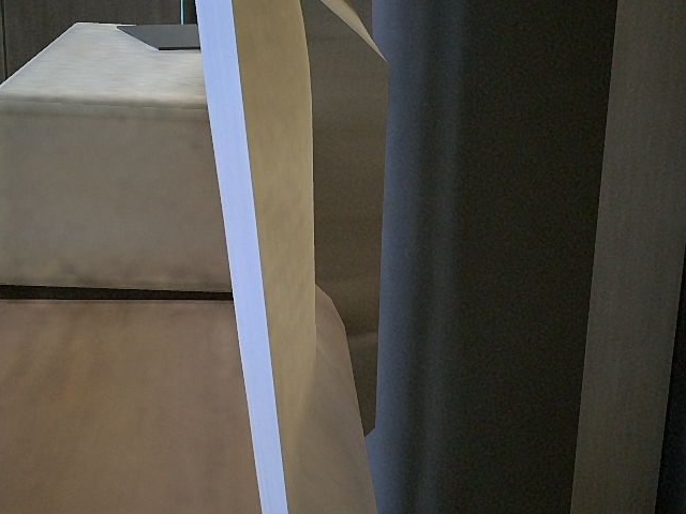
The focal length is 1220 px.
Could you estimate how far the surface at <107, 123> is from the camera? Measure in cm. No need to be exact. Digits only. 26
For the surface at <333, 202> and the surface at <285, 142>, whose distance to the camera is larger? surface at <333, 202>
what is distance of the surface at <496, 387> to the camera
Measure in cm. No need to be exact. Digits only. 31
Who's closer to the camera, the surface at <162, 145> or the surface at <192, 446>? surface at <192, 446>
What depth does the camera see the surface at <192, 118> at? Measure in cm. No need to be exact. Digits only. 26
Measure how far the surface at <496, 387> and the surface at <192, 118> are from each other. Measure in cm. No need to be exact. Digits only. 10
